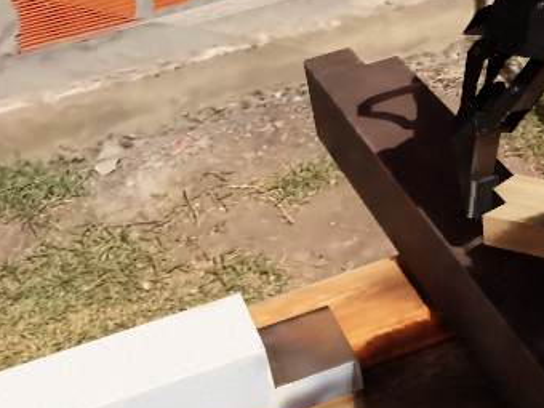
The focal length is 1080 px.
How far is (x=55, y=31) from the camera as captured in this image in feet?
7.150

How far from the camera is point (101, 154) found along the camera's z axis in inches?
88.48

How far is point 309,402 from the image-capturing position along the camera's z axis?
0.609 m

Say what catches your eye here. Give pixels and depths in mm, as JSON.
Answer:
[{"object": "white beam", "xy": [199, 386], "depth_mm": 581}]

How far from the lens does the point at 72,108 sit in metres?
2.181

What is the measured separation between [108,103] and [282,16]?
1.280 feet

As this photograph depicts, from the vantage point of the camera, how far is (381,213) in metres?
0.727

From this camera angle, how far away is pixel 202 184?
2.104 metres

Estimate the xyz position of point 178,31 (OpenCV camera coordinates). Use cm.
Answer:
(-18.3, -34.0, 216.1)

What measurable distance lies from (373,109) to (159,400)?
0.269 meters

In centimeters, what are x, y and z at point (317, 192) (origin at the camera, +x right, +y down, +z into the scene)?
(8.5, -2.1, 202.1)

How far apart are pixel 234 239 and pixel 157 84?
0.427m

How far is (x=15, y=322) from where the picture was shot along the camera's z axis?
74.53 inches

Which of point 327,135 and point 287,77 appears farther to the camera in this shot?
point 287,77

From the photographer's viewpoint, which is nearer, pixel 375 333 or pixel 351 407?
pixel 351 407

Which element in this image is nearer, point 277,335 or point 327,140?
point 277,335

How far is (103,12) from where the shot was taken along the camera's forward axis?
2.186 m

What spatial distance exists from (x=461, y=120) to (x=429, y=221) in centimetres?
8.8
